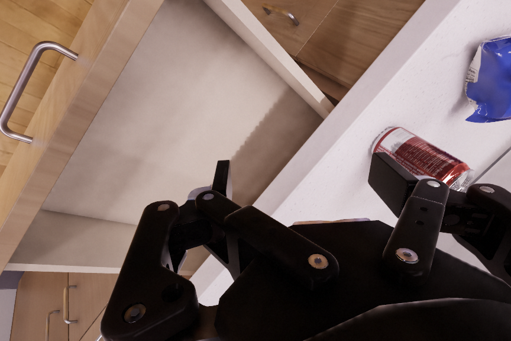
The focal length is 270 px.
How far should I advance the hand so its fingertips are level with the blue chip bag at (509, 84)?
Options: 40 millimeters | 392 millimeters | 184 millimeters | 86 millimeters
184 millimeters
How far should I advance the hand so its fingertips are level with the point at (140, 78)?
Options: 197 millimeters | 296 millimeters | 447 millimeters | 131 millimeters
197 millimeters
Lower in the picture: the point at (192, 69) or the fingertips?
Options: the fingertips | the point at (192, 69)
the fingertips
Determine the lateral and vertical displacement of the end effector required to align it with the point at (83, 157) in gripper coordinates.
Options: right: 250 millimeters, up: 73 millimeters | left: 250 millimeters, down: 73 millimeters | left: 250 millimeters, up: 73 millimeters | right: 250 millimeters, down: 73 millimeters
left: 250 millimeters, down: 73 millimeters
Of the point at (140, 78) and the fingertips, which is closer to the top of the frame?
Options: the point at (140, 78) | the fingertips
the point at (140, 78)
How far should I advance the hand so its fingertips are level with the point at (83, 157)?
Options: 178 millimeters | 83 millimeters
178 millimeters
